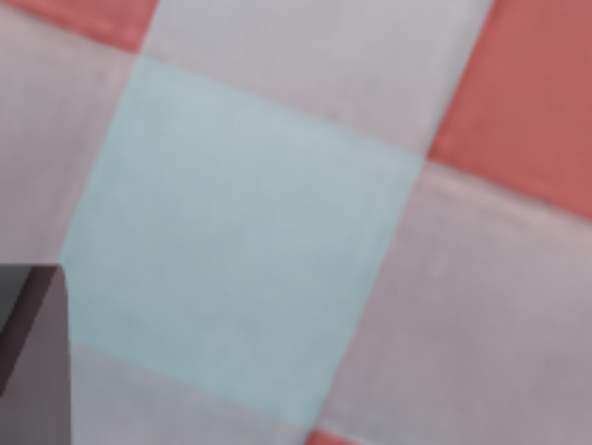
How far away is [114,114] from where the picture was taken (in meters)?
0.28

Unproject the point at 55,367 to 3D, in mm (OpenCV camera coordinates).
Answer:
(-15, 9, 135)

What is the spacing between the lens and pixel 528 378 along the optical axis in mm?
295

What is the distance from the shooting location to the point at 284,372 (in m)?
0.29

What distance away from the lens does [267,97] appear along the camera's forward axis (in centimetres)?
28.5

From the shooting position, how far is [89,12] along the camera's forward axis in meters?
0.28

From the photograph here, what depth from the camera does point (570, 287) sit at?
292 millimetres

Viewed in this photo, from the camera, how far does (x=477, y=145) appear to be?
0.29m

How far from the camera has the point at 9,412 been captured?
116 millimetres

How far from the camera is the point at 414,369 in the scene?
0.29 meters
